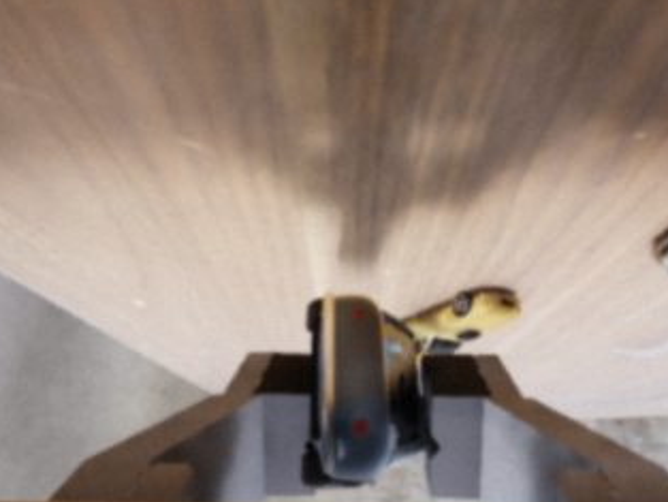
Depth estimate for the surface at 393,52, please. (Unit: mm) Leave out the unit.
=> 74
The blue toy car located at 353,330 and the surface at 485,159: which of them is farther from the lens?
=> surface at 485,159
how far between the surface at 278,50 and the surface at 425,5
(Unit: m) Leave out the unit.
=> 0.026
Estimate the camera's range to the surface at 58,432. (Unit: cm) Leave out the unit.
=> 78.0
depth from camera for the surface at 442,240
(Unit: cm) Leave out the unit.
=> 14.1
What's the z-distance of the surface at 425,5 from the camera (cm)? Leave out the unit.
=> 6.5
